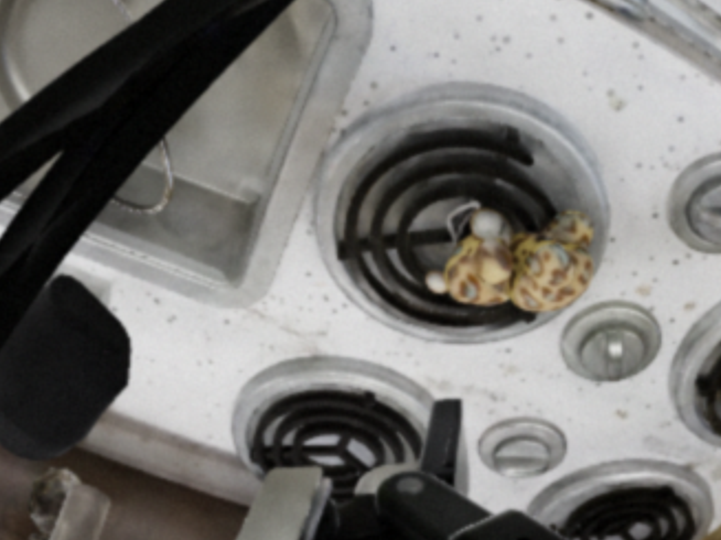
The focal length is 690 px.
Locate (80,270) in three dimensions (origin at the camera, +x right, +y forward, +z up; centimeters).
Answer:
(-15.3, 35.8, 0.3)

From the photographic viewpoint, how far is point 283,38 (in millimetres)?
340

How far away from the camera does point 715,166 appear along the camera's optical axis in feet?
0.88

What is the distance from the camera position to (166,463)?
44.9 centimetres

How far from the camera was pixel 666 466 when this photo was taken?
38.6 centimetres

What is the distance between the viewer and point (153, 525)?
42.8cm

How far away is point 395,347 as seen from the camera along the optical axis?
361 mm

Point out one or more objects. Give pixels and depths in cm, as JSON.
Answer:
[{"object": "small spotted toy", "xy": [525, 272], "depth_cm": 25.3}]

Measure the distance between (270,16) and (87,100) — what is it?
0.043 ft

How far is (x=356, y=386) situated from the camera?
0.37 metres

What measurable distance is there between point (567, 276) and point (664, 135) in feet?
0.28

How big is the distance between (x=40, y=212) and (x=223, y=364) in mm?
348

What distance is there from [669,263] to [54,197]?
311 millimetres

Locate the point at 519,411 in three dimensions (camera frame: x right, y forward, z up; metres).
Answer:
(0.089, 0.377, -0.080)

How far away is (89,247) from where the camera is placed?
1.135ft
